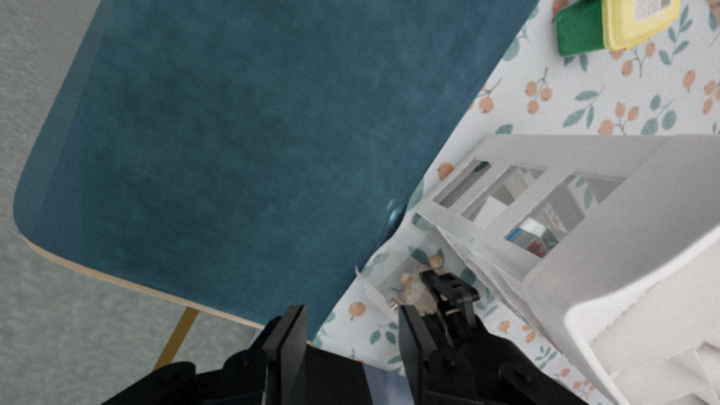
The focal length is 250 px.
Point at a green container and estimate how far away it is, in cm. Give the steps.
Location: (585, 26)
Opposite edges: (555, 30), (602, 26)
Size in the image = √((602 − 555)² + (30 − 26)²) = 47 px
Real size ≈ 5.3 cm
Distance from the camera = focal length × real size / size in the image = 250 × 5.3 / 47 = 28.2 cm
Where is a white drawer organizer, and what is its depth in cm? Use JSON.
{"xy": [639, 196], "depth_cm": 15.9}
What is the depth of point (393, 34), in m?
0.29
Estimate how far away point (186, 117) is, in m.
0.26
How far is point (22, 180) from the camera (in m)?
0.25
